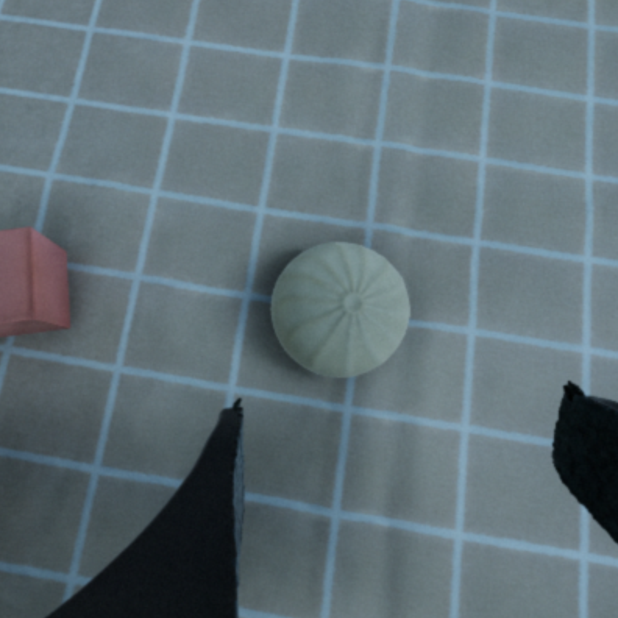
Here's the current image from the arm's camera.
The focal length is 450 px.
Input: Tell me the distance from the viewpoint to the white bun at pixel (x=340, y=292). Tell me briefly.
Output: It's roughly 15.3cm from the lens.
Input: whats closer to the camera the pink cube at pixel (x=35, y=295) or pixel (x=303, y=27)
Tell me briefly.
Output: The pink cube at pixel (x=35, y=295) is nearer the lens.
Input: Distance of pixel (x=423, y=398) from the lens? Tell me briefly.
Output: The camera is 19.3cm from pixel (x=423, y=398).
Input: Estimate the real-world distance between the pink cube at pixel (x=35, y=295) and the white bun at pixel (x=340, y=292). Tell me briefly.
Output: ~10.6cm
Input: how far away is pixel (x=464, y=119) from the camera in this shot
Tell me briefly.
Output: Somewhere near 21.5cm.
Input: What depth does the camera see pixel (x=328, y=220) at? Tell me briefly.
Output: I'd estimate 19.8cm.
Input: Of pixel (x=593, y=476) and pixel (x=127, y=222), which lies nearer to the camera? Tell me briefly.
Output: The nearer one is pixel (x=593, y=476).
